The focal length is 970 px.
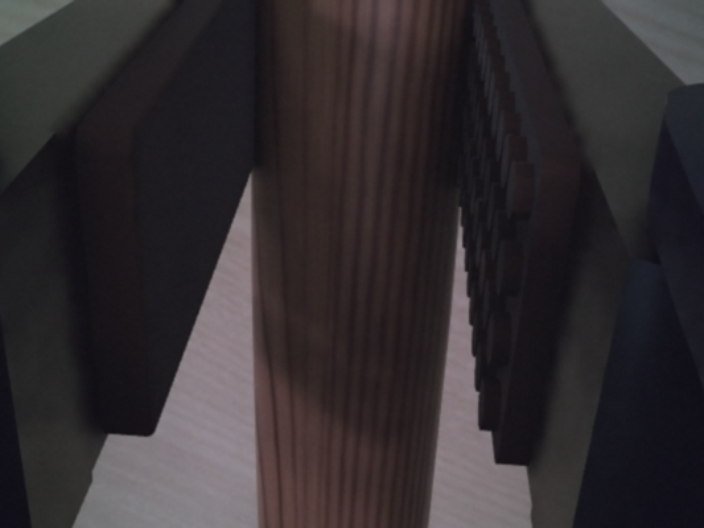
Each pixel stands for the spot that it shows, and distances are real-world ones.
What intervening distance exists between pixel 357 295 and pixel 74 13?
0.127ft

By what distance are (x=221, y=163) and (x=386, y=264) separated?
2.1cm

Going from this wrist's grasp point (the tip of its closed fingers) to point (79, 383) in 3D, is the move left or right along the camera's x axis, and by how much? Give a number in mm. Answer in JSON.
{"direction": "left", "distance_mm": 16}

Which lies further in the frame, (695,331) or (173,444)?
(173,444)

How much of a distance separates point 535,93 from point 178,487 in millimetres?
196

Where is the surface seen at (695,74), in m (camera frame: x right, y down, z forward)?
(0.080, -0.044, 0.228)

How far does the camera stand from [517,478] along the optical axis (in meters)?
0.231

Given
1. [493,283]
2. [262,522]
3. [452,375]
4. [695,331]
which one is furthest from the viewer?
[452,375]

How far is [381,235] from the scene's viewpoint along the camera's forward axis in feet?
0.294

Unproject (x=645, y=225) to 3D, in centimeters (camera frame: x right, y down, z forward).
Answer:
(1.2, -0.2, 4.1)

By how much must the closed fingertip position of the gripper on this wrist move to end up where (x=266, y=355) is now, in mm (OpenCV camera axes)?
(-10, 31, 4)

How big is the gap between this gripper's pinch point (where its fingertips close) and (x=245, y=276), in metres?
0.140

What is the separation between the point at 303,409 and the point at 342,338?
1.1 centimetres

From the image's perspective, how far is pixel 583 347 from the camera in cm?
4.6

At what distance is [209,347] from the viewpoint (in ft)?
0.770

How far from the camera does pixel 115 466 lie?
23.6 cm

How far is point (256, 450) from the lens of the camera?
0.366 ft

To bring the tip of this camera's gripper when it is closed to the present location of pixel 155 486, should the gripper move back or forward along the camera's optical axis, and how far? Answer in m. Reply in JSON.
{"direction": "forward", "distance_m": 0.137}

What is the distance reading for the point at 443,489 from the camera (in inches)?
9.14

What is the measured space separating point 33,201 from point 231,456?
0.646ft

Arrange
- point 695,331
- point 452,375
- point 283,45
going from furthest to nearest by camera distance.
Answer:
point 452,375, point 283,45, point 695,331

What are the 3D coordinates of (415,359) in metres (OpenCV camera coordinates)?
(0.006, 0.010, 0.098)

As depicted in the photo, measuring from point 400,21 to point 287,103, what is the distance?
0.045 ft

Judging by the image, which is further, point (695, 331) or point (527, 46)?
point (527, 46)

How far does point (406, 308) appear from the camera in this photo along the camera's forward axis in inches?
3.69

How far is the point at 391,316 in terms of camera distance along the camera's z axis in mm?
93

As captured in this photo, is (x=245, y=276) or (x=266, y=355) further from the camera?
(x=245, y=276)
